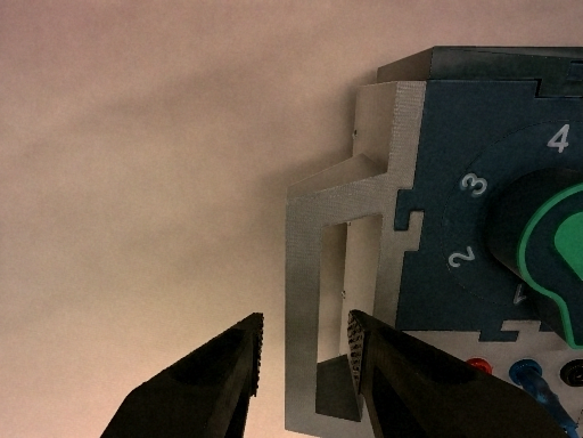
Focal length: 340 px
With respect to the fingers, the surface at 170,277 is located on the left.
The in-plane displacement between the gripper axis and the surface at 73,185 amounts to 0.139 m to the left and 0.035 m up.
To bring the tool in line with the surface at 416,16, nudge it right.
